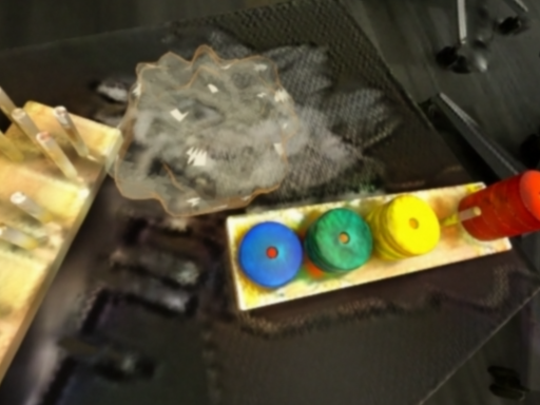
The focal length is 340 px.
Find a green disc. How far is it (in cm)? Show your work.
Location: (354, 248)
Endpoints: (341, 207), (341, 272)
Span in the image = 272 - 207 = 65 px
Physical span ≈ 3.7 cm
Depth = focal length × physical span / span in the image = 340 × 3.7 / 65 = 19.4 cm
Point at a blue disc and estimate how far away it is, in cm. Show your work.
Location: (255, 251)
Endpoints: (246, 278), (293, 232)
Span in the image = √((293 - 246)² + (278 - 232)²) = 66 px
Physical span ≈ 3.7 cm
Depth = focal length × physical span / span in the image = 340 × 3.7 / 66 = 19.1 cm
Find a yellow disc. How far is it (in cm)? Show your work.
Location: (428, 237)
Endpoints: (394, 197), (423, 255)
Span in the image = √((423 - 394)² + (255 - 197)²) = 65 px
Physical span ≈ 3.6 cm
Depth = focal length × physical span / span in the image = 340 × 3.6 / 65 = 18.8 cm
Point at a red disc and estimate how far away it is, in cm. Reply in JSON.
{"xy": [473, 199], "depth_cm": 23.7}
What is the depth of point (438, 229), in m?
0.200
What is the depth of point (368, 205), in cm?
23.0
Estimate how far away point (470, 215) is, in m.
0.206
